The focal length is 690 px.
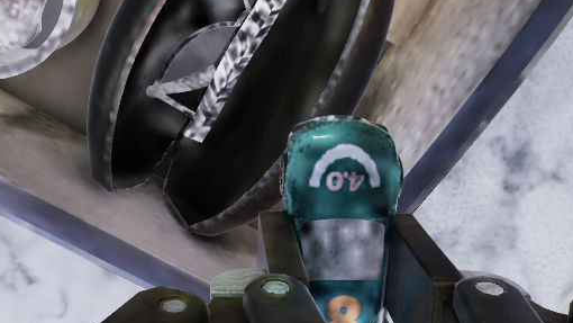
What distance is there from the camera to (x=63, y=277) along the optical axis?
380mm

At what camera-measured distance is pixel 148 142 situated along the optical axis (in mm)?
342

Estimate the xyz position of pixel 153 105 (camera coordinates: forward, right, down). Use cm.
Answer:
(34.0, -6.7, -2.8)

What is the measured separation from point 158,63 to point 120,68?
0.203ft

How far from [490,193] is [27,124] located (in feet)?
0.81

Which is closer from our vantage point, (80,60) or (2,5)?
(2,5)

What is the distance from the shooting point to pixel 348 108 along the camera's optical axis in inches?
11.47

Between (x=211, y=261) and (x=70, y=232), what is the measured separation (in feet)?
0.23

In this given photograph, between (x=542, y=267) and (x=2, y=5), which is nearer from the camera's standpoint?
(x=2, y=5)

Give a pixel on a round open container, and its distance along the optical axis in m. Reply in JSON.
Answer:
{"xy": [1, 2], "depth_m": 0.283}

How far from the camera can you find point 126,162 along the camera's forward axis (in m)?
0.34

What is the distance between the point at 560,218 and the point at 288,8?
189mm

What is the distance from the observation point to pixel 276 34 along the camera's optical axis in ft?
1.11

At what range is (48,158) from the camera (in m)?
0.31

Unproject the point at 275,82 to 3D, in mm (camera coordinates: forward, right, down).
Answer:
(343, -6, -39)

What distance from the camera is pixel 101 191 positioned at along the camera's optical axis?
1.006ft

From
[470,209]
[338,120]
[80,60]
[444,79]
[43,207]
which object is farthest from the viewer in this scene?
[470,209]

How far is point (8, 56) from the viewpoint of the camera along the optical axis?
0.31 m
